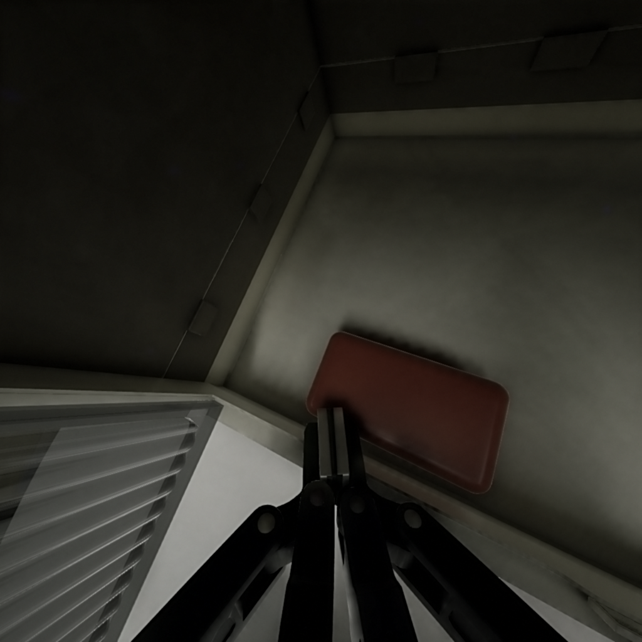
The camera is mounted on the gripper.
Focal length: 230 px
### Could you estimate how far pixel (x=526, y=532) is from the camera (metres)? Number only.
0.120

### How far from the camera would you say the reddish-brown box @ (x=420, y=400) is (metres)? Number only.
0.121

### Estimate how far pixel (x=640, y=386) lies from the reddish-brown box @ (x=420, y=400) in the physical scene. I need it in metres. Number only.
0.124

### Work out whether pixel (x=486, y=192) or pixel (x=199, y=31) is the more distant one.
pixel (x=486, y=192)

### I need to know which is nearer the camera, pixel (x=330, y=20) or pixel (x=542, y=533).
pixel (x=542, y=533)

